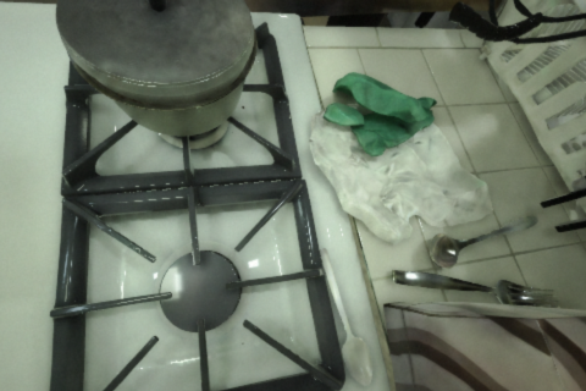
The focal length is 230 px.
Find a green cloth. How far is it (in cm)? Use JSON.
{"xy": [386, 128], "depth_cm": 29.0}
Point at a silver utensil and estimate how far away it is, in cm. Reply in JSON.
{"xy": [446, 259], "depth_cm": 26.2}
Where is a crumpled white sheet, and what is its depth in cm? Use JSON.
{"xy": [394, 177], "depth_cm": 28.2}
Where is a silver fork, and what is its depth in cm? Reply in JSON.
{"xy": [436, 280], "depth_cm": 25.0}
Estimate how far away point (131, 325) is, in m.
0.243
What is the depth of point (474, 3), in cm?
50.7
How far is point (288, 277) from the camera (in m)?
0.224
